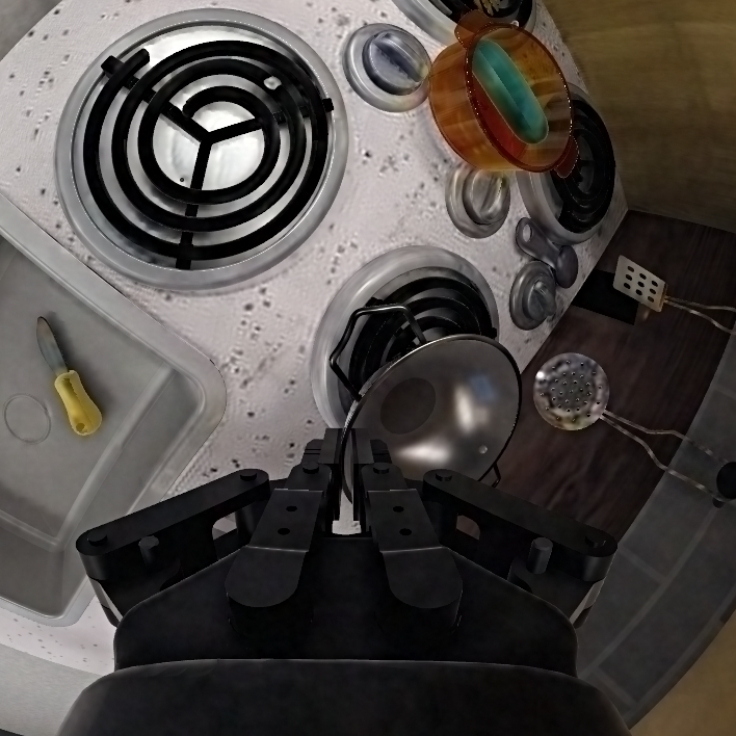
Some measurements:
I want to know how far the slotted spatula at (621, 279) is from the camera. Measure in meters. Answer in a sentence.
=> The slotted spatula at (621, 279) has a depth from the camera of 0.205 meters.
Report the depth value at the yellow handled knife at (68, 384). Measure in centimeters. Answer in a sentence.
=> In this image, the depth of the yellow handled knife at (68, 384) is roughly 18.0 centimeters.
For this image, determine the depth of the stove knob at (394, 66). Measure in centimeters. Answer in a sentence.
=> The stove knob at (394, 66) appears at a camera distance of 14.6 centimeters.
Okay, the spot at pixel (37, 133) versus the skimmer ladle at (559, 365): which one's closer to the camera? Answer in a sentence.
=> The nearer to the camera, of the spot at pixel (37, 133) and the skimmer ladle at (559, 365), is the spot at pixel (37, 133).
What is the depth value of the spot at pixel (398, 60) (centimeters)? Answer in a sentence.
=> From the lens, the spot at pixel (398, 60) is about 14.3 centimeters away.
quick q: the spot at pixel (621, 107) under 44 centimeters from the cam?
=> Yes.
